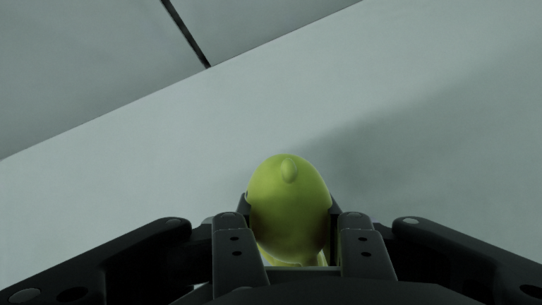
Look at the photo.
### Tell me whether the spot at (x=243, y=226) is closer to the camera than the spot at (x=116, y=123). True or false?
True.

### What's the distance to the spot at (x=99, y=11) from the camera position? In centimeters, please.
27.7 centimetres.

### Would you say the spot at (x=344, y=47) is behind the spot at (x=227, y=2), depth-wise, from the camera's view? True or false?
True.

